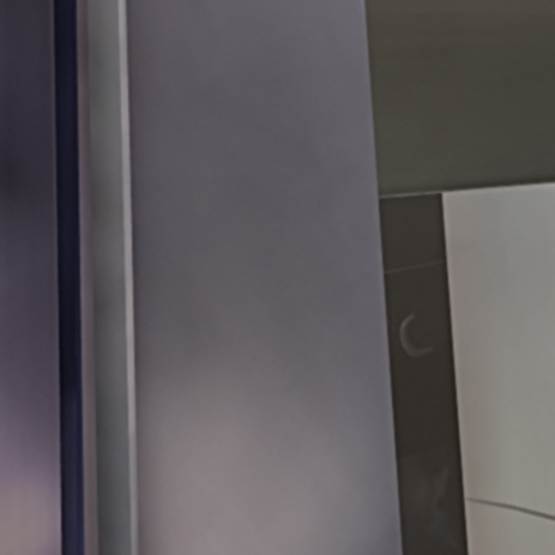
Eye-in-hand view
Operator: At what distance from the camera does point column 291, row 299 appear (metres)? Roughly is fine. Reply in plain English.
Robot: Around 0.10 m.
Operator: Give the depth of point column 41, row 40 relative to the camera. Answer in metres. Roughly is fine. Reply in plain English.
Robot: That's 0.09 m.
Operator: 0.043 m — is point column 142, row 185 closer than that to the camera? (Y/N)
Robot: N
Operator: Is point column 319, row 440 nearer than 0.05 m to the camera or not? (Y/N)
Robot: N
Operator: How far back from the lens is point column 30, row 448 (metres)? Roughly is fine. Reply in plain English.
Robot: Looks like 0.09 m.
Operator: How far is point column 41, row 40 located from point column 319, row 440 (metres)? Roughly is fine. Reply in plain English.
Robot: Around 0.04 m, point to point.
Operator: How far into the scene is point column 120, row 355, counting from the camera (metres)? Roughly is fine. Reply in plain English.
Robot: I'd say 0.08 m.
Operator: How far does point column 120, row 355 sit from point column 30, row 448 (metres)? Roughly is fine. Reply in plain English.
Robot: approx 0.01 m
